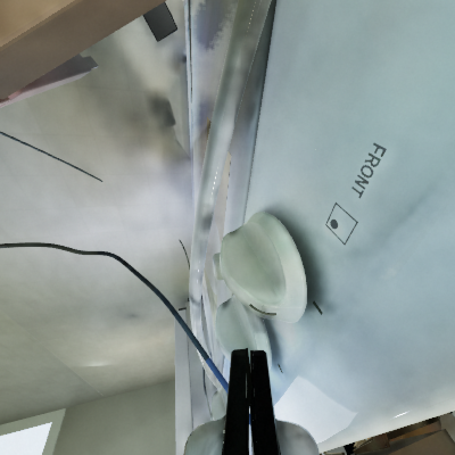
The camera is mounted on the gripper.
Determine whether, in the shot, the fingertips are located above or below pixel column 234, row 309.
below
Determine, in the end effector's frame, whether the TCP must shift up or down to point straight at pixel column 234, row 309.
down
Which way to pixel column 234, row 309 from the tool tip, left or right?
left
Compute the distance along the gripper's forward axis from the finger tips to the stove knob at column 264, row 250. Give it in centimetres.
1.9
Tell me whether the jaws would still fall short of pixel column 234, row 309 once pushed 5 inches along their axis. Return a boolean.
false
